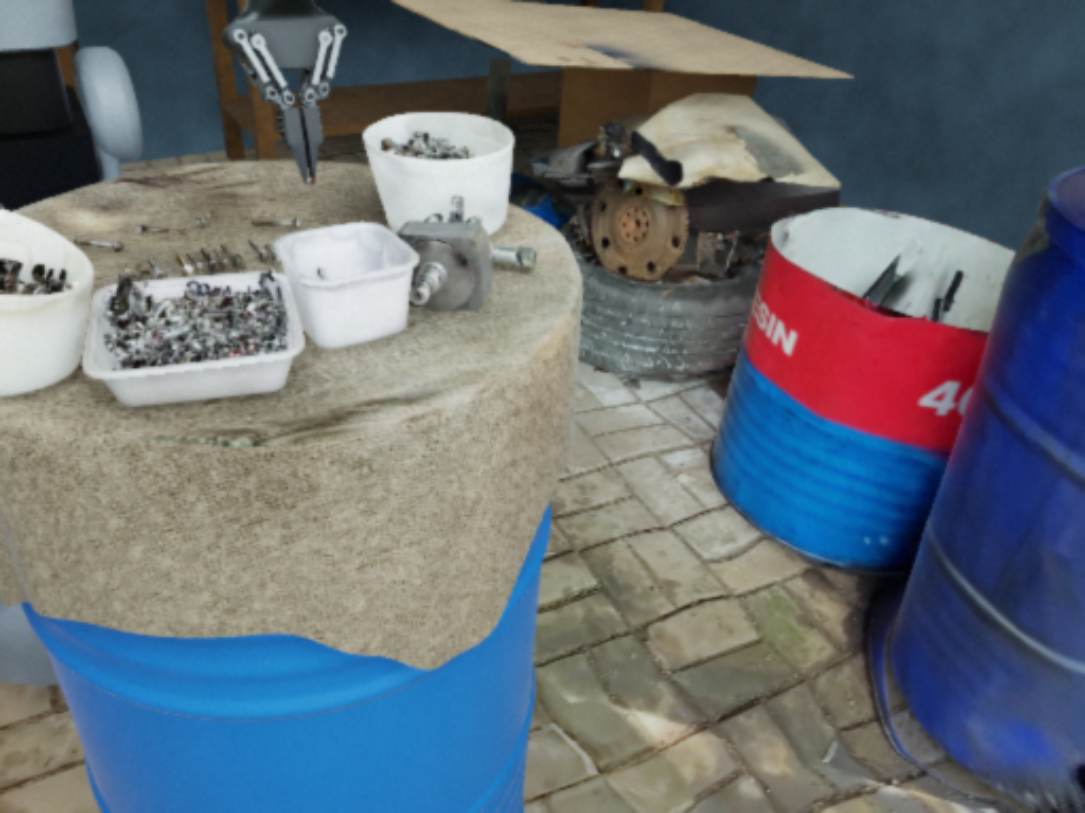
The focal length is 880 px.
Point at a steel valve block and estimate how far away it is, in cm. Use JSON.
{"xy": [454, 272], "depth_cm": 76.1}
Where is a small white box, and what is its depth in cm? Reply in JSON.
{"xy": [354, 316], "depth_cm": 71.1}
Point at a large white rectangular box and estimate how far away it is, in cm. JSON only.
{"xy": [215, 386], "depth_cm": 62.7}
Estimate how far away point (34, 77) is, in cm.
102.5
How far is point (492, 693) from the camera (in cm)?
93.4
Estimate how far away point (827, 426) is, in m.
1.676
